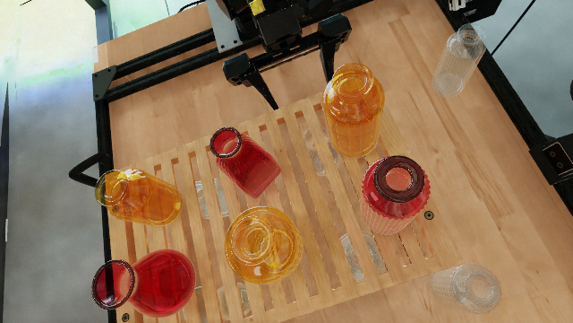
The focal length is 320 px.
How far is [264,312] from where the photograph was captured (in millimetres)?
354

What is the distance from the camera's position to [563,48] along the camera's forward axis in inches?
51.77

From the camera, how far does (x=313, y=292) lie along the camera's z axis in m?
0.507

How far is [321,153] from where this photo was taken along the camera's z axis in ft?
1.315

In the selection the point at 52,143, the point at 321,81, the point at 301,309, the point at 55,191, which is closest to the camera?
the point at 301,309

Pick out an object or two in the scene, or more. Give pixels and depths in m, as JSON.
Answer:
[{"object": "wooden slatted shelf", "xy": [428, 219], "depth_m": 0.351}, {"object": "clear vase", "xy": [446, 83], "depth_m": 0.531}, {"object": "red vase", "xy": [175, 274], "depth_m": 0.338}, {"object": "yellow vase", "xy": [265, 230], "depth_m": 0.279}]

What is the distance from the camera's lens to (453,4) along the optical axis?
579 millimetres

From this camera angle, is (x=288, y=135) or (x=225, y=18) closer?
(x=288, y=135)

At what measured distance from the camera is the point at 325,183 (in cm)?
56.1

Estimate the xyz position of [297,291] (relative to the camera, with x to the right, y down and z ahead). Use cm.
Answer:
(1.2, 14.3, 35.4)

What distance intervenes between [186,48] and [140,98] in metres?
0.151

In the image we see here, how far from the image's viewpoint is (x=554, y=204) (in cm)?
47.9

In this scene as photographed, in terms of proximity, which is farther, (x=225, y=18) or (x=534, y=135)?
(x=225, y=18)

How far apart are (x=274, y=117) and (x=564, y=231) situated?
1.473 ft

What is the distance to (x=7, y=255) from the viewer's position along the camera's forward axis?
153.6 centimetres

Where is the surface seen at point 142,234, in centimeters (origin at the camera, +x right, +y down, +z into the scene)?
(-18.5, 9.4, 41.5)

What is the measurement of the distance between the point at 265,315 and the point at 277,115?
0.244m

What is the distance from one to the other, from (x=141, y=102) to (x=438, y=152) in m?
0.608
